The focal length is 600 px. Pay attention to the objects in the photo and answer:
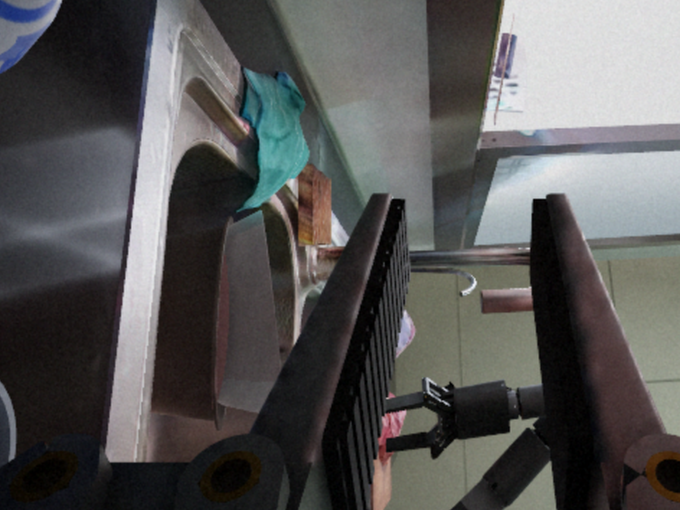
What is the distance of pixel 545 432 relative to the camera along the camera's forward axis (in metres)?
0.93

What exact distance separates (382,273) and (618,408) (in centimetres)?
4.6

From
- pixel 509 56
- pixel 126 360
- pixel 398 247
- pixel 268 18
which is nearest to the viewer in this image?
pixel 398 247

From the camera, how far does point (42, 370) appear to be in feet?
0.93

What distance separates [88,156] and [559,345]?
0.908 ft

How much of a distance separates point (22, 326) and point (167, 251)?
1.000 ft

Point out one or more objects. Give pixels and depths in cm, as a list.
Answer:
- teal cloth [265, 92]: 56.6 cm
- steel faucet spout [509, 255]: 77.2 cm

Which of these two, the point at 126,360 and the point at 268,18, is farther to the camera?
the point at 268,18

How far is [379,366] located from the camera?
101mm

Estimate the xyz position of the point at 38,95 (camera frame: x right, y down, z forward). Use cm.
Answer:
(-11.9, -6.8, 27.6)

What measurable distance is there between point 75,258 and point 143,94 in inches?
4.22

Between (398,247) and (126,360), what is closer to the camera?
(398,247)

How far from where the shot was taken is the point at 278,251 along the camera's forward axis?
0.75 meters

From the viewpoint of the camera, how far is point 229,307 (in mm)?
549

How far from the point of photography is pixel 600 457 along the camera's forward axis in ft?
0.23

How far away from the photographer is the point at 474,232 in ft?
4.87

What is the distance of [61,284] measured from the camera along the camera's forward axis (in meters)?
0.29

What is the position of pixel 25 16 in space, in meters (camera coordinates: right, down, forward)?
(-0.085, -0.069, 0.187)
